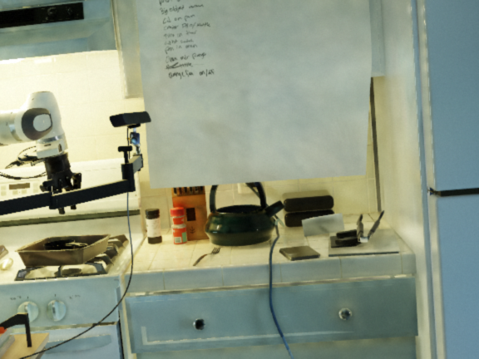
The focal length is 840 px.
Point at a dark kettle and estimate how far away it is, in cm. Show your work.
Position in the image: (220, 226)
Edge pixels: (208, 214), (275, 214)
Span in the image = 275 - 208 = 67 px
Physical span ~ 19.6 cm
Depth = focal length * physical span / span in the image = 840 * 19.6 / 67 = 245.7 cm
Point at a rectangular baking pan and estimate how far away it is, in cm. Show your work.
Position in the image: (48, 258)
Edge pixels: (18, 252), (106, 248)
Span in the image = sqrt((106 - 18)**2 + (252 - 248)**2) = 88 px
Physical span ~ 25.4 cm
Depth = focal length * physical span / span in the image = 840 * 25.4 / 88 = 242.5 cm
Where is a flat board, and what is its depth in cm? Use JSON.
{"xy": [382, 237], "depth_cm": 235.6}
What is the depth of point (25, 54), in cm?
234.1
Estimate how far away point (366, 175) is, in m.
2.758
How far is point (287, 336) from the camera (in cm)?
216.7
